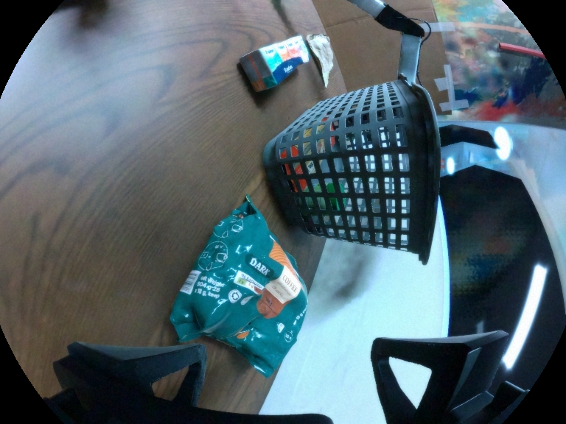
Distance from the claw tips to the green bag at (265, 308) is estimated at 17.2 cm.
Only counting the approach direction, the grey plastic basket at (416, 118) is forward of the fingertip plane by 7.4 cm.
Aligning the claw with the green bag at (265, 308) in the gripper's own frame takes 2.7 cm to the left and 2.8 cm down.
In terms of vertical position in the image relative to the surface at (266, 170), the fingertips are further down.
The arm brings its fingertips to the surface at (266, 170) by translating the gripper 3.4 cm to the left, 18.8 cm up and 25.2 cm forward.
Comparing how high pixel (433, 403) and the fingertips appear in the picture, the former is lower.
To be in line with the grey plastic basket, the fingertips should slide 15.3 cm to the right.
